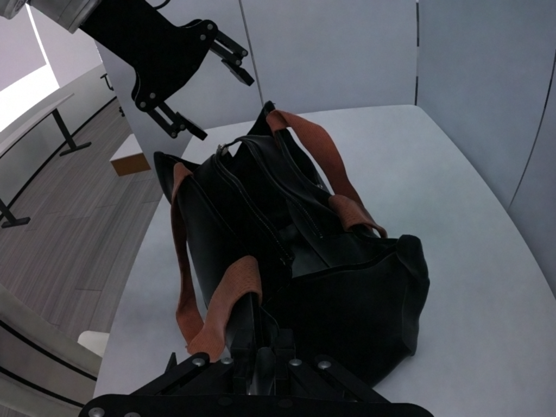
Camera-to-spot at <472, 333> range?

The spot at <472, 333> sits about 23.0 cm away.

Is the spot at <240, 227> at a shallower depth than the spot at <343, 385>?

no

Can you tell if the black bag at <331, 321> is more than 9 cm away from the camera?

yes

